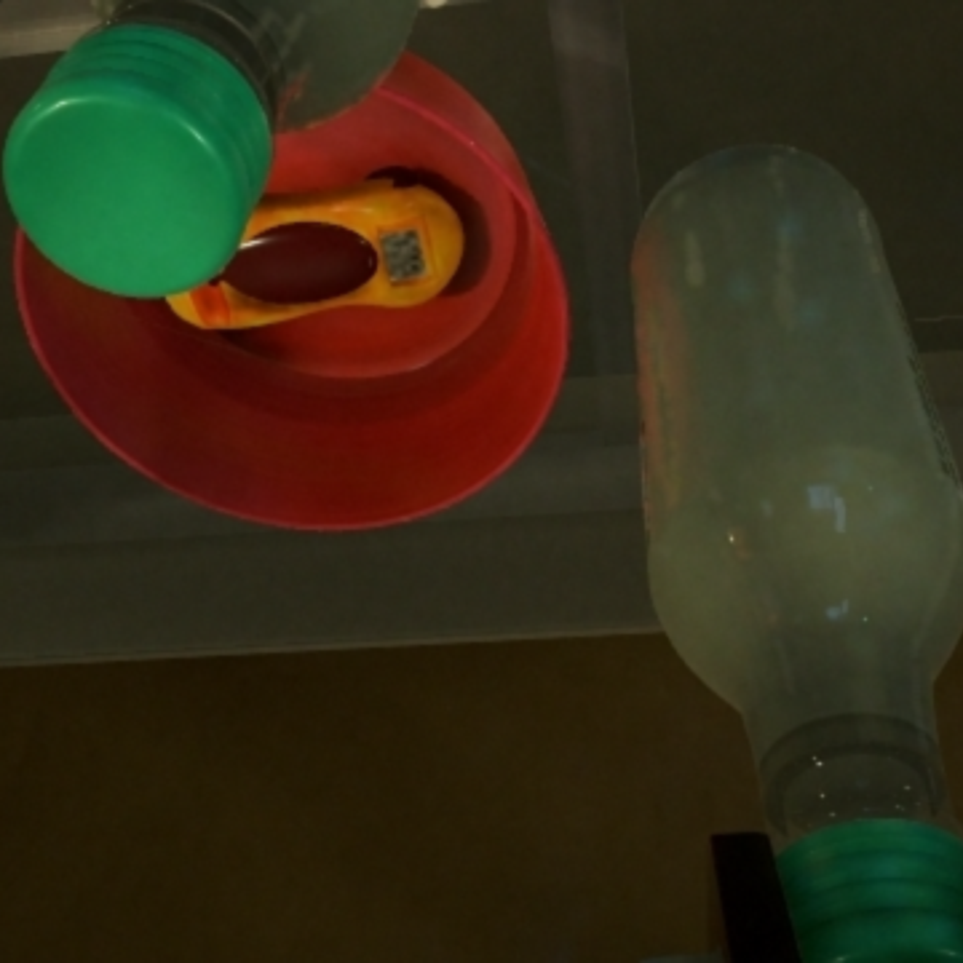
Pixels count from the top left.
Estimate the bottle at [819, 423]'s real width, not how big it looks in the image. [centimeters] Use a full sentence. The estimated width of the bottle at [819, 423] is 4.5 centimeters.
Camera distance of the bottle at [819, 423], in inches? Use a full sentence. The camera sees the bottle at [819, 423] at a depth of 7.3 inches.
